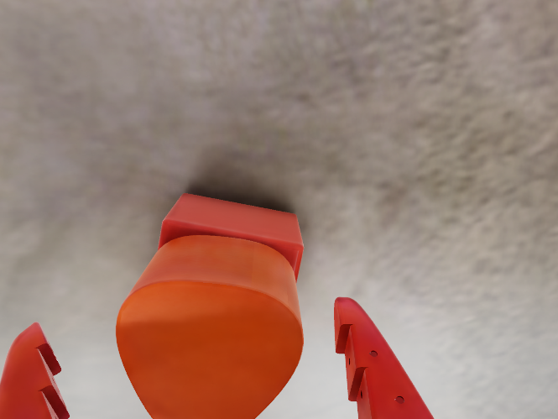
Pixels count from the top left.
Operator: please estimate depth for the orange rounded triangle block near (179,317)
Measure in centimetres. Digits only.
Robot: 11.2
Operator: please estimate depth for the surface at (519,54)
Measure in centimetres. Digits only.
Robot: 17.5
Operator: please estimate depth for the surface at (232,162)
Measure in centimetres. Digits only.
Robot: 18.0
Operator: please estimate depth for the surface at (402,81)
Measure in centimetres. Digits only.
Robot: 17.6
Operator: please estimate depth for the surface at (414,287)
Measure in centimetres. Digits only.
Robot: 19.0
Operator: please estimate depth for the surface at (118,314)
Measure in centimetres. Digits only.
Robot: 11.1
